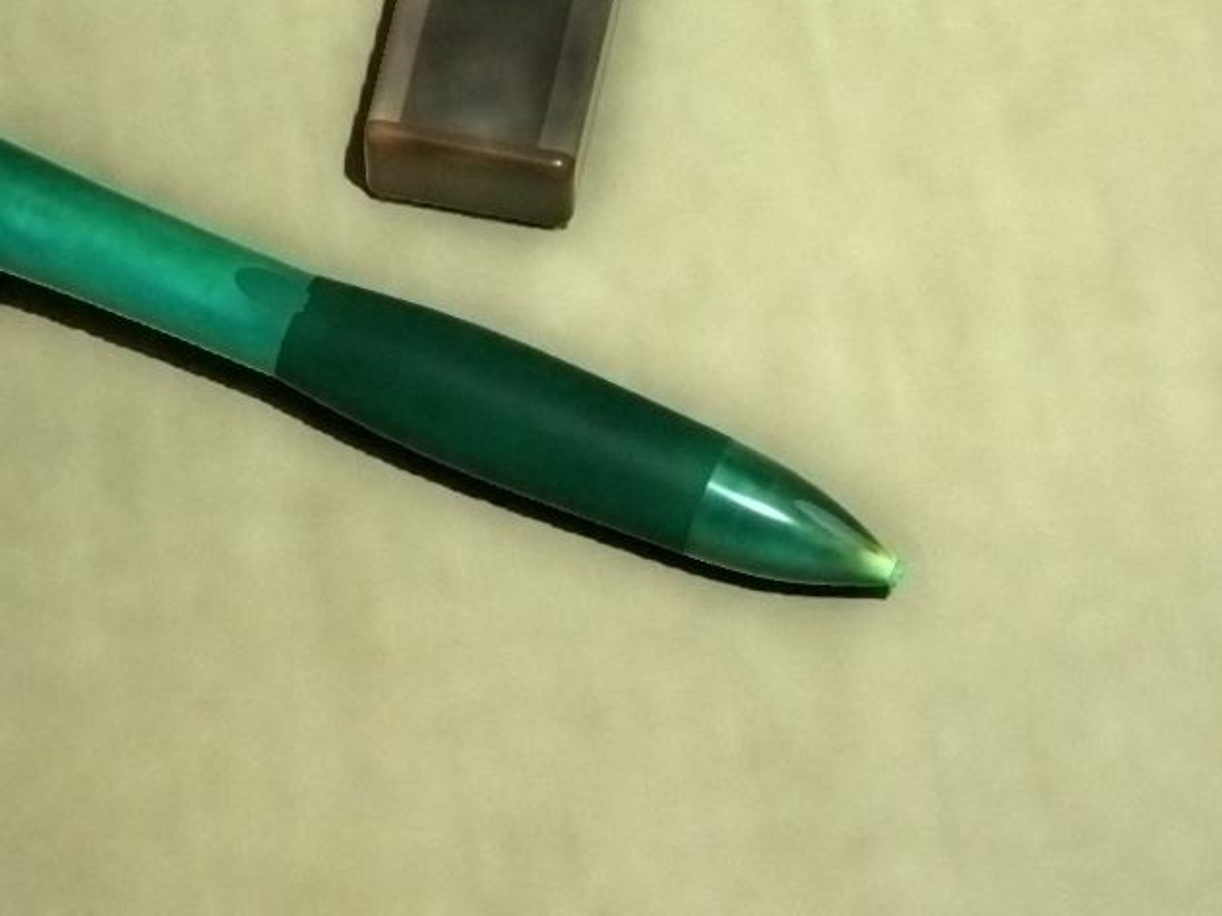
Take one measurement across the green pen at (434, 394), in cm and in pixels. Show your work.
Actual size ≈ 1.2 cm
Opposite edges: (413, 450), (465, 319)
Size in pixels = sqrt((465 - 413)^2 + (450 - 319)^2) = 141 px
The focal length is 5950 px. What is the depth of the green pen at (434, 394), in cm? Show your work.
Depth = focal length * actual size / size in pixels = 5950 * 1.2 / 141 = 50.6 cm
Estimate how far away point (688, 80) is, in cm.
53.9
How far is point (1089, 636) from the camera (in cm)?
51.5
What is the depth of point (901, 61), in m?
0.541
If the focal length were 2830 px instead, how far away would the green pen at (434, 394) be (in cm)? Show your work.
Depth = focal length * actual size / size in pixels = 2830 * 1.2 / 141 = 24.1 cm
